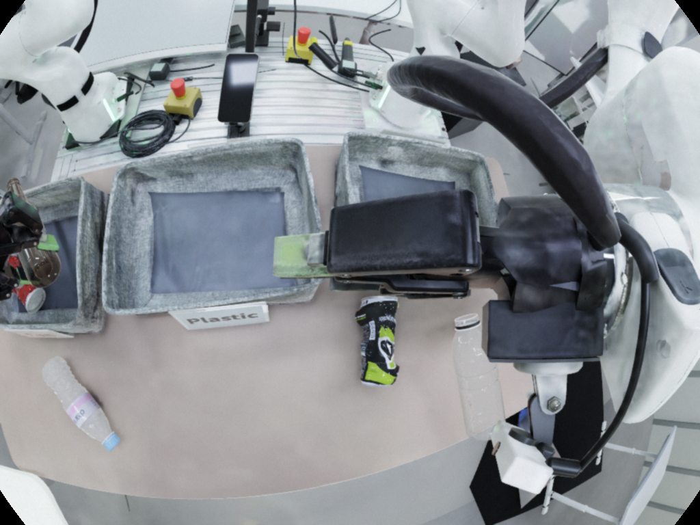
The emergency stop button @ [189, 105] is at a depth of 51 cm.
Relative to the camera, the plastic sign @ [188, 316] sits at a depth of 32 cm.
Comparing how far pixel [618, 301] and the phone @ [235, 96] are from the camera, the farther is the phone @ [235, 96].
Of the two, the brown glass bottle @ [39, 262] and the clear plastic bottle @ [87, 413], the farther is the clear plastic bottle.
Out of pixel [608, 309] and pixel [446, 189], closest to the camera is pixel [608, 309].
